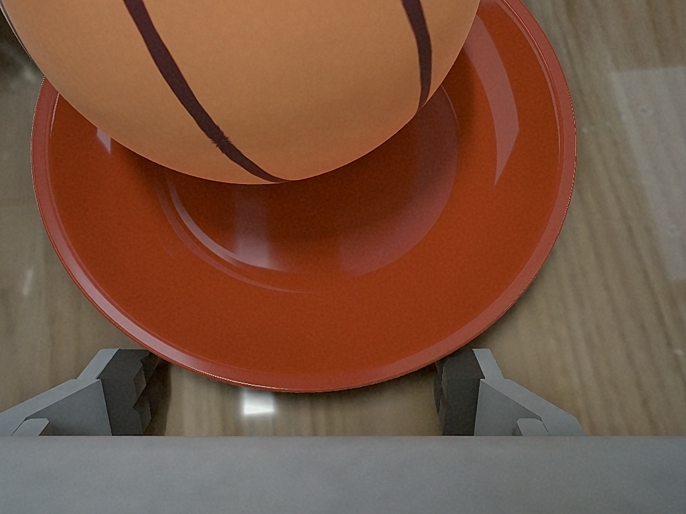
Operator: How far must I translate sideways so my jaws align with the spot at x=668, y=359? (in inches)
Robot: right by 4.5 inches
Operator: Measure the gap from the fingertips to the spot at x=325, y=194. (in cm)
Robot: 5.6 centimetres
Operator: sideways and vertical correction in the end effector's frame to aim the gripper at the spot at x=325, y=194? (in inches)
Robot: right by 0.3 inches, up by 1.7 inches
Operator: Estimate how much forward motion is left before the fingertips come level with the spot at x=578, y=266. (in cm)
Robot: 2.5 centimetres
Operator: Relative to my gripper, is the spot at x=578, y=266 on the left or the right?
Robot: right
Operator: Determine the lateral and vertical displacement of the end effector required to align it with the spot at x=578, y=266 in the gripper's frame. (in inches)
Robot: right by 3.5 inches, up by 0.8 inches
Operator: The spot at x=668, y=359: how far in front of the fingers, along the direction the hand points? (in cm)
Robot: 0.7 centimetres
